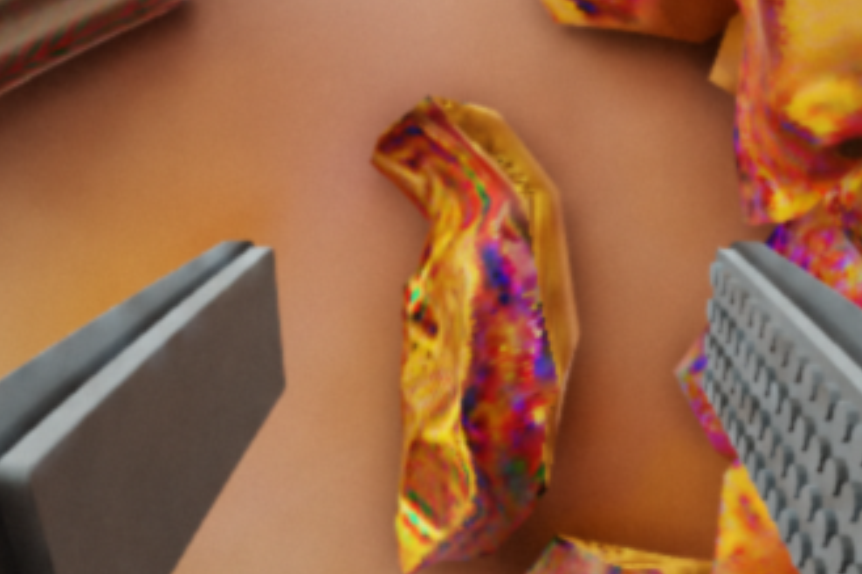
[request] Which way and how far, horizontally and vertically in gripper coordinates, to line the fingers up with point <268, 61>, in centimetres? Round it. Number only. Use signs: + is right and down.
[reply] [-6, -3]
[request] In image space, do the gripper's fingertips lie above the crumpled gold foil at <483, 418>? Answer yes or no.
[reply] Yes.
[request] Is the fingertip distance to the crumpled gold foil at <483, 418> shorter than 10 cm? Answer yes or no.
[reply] Yes.
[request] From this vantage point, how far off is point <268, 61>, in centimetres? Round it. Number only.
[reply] 19
